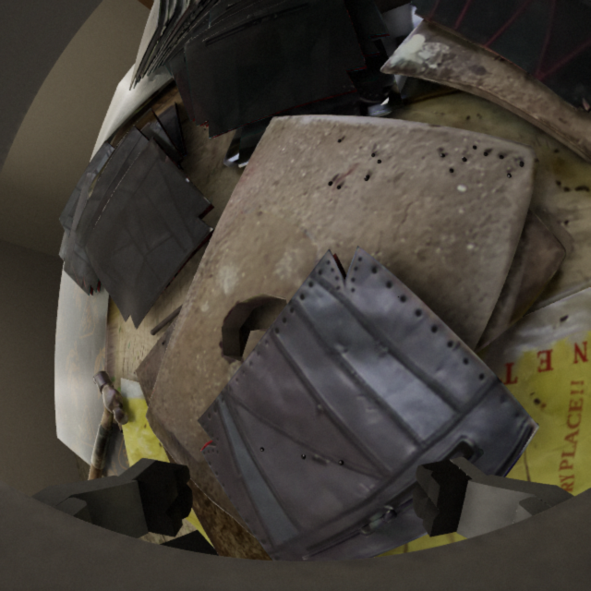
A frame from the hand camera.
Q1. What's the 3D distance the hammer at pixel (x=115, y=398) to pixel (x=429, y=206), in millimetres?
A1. My estimate is 421 mm.

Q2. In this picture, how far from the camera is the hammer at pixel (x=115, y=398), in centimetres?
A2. Approximately 34.9 cm.

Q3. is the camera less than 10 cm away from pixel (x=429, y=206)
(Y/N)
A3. N

